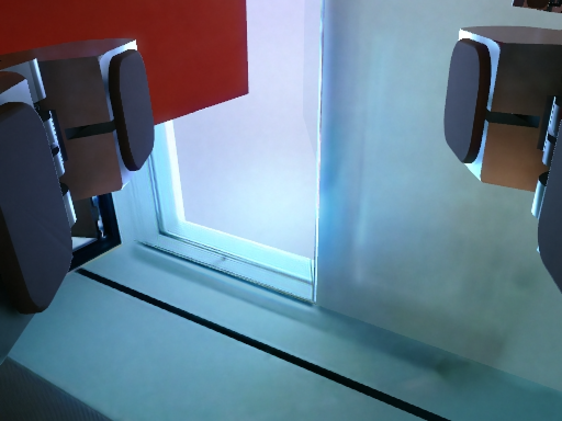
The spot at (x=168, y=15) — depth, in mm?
906 millimetres

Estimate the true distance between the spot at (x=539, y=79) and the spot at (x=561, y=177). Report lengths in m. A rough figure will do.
0.04 metres

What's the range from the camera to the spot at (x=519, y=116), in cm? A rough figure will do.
11 centimetres

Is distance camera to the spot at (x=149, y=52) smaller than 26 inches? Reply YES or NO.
NO

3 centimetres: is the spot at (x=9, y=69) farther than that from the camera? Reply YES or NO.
YES

